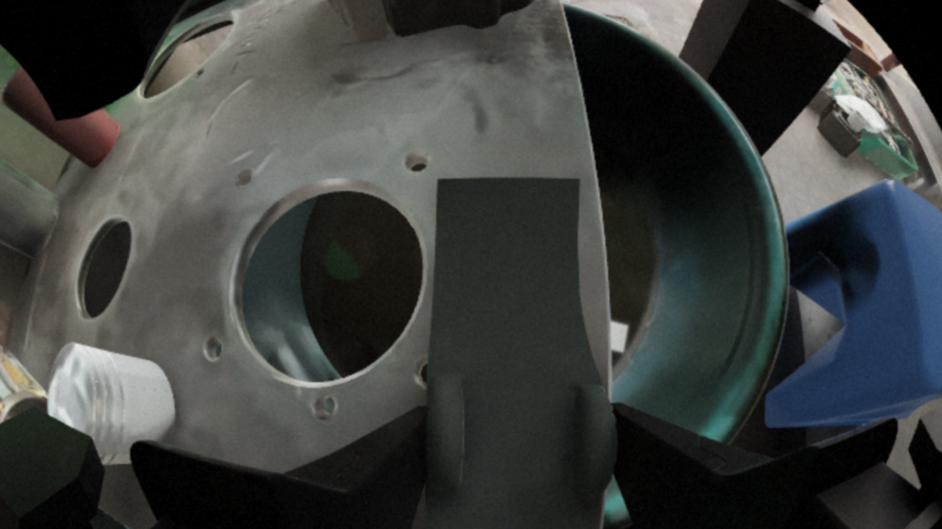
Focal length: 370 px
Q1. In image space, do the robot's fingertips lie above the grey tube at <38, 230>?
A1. No

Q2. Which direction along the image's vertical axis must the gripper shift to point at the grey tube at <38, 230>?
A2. Up

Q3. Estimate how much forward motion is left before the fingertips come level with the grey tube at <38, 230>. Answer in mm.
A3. About 28 mm

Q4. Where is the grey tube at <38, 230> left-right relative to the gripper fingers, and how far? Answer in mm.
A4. 321 mm to the left

